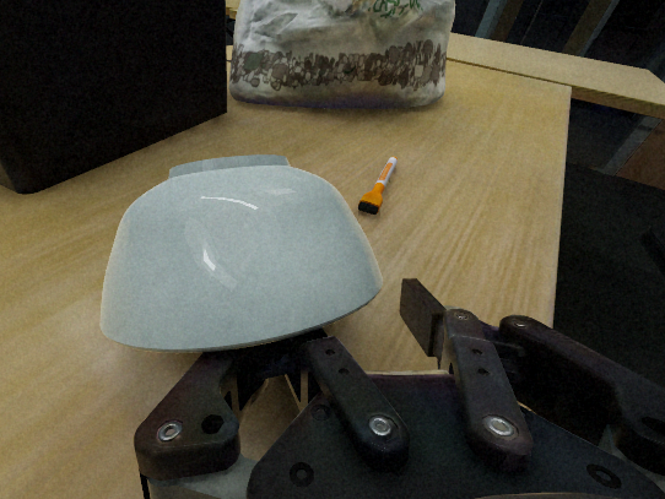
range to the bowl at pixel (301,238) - 10.7 cm.
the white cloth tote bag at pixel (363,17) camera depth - 40.0 cm.
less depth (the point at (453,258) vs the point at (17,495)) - The point at (17,495).
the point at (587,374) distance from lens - 10.3 cm.
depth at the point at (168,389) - 14.7 cm.
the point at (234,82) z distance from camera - 45.0 cm.
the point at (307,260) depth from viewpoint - 10.5 cm.
